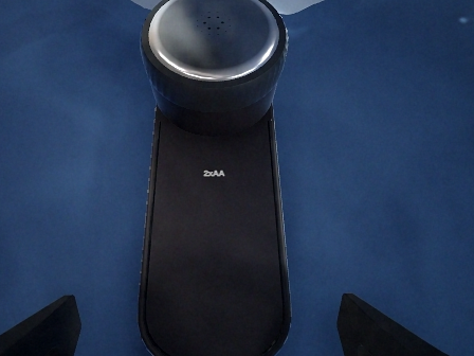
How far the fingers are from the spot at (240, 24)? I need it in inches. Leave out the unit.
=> 4.0
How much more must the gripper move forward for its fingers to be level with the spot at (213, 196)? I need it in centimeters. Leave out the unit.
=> 3.7
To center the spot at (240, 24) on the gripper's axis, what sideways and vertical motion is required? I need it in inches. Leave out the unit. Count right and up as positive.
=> (0.5, 3.2)
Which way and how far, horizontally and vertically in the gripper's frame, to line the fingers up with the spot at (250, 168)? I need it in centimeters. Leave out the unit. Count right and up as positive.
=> (1.6, 2.9)
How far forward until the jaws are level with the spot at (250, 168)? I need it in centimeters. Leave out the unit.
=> 4.7
